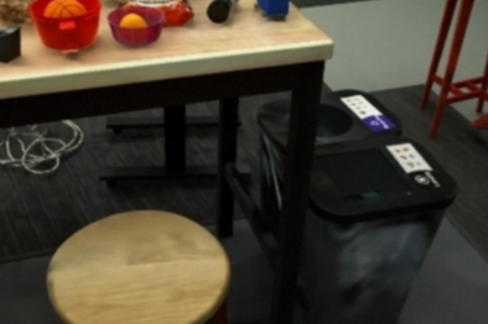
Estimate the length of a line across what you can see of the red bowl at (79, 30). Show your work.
Physical size ≈ 12.7 cm
Opposite edges: (33, 22), (99, 22)
Size in pixels = 99 - 33 = 66 px
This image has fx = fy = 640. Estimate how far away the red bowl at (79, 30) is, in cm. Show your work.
Depth = focal length · physical size / size in pixels = 640 · 12.7 / 66 = 123.2 cm
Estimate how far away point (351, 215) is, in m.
1.553
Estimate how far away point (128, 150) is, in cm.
274.4
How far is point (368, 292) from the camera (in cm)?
179.3
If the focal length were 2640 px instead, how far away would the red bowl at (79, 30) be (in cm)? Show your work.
Depth = focal length · physical size / size in pixels = 2640 · 12.7 / 66 = 508.0 cm
